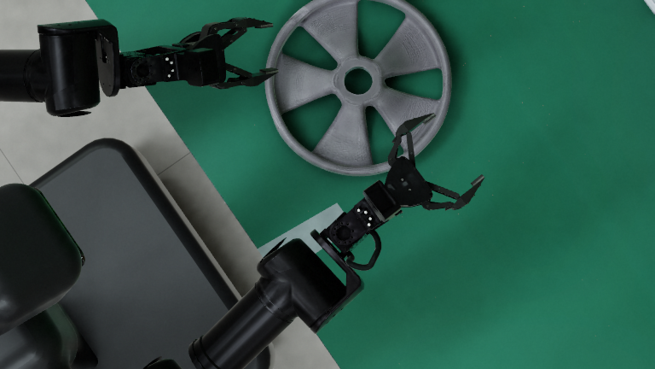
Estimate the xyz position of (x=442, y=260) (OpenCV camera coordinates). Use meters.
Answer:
(0.180, 0.120, 2.608)

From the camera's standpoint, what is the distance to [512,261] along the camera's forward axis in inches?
102.53

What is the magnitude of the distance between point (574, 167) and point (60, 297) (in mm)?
948

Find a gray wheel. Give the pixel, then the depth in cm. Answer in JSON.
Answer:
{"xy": [321, 20], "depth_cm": 263.8}

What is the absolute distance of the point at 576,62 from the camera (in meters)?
2.626

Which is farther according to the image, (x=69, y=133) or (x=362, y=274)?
(x=69, y=133)

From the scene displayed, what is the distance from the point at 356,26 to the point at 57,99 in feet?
1.822

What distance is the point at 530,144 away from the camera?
8.589 feet

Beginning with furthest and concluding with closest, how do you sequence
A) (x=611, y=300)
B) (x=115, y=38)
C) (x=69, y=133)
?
(x=69, y=133)
(x=611, y=300)
(x=115, y=38)

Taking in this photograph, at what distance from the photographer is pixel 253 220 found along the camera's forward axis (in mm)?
2624

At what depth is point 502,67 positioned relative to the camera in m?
2.629

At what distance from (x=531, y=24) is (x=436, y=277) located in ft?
1.403

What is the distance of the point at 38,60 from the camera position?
2.312m

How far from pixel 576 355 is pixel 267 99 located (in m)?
0.625

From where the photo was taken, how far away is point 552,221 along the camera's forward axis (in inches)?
102.64

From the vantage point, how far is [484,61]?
263.1 cm

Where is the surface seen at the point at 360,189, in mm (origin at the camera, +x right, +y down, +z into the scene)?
(52, 7, 2622)

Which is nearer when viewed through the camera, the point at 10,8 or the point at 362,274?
the point at 362,274
